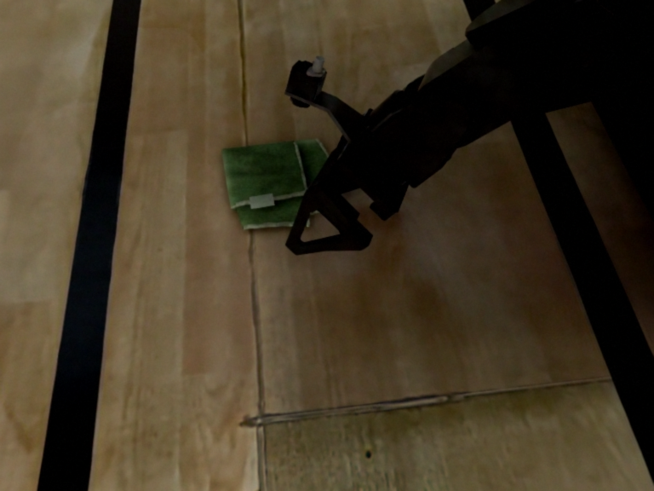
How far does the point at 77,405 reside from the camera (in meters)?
0.559

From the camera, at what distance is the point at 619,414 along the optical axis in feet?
1.748

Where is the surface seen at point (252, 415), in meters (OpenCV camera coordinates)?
(-0.060, 0.137, 0.546)

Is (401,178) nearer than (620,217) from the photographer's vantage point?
Yes

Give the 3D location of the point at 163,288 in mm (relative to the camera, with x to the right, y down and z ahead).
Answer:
(-150, 40, 625)

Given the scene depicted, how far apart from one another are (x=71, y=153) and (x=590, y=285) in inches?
21.55

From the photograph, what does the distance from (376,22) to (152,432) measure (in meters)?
0.572

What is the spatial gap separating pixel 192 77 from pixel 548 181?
425 millimetres

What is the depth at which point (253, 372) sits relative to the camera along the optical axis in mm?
569

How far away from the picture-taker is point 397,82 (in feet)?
2.580

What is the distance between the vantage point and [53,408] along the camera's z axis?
1.830ft

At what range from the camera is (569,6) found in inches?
15.81

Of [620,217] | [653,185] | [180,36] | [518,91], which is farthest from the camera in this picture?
[180,36]

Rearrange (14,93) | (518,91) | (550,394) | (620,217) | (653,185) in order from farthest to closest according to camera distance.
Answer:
1. (14,93)
2. (620,217)
3. (653,185)
4. (550,394)
5. (518,91)

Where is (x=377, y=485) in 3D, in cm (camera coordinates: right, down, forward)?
(3.8, 18.0, 50.8)

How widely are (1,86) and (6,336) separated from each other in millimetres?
361

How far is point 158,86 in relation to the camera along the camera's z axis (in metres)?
0.801

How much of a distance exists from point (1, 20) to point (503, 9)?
717mm

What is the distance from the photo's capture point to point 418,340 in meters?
0.581

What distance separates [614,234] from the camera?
0.639 m

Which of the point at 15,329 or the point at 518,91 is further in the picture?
the point at 15,329

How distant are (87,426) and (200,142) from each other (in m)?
0.327

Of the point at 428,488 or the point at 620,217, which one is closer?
the point at 428,488
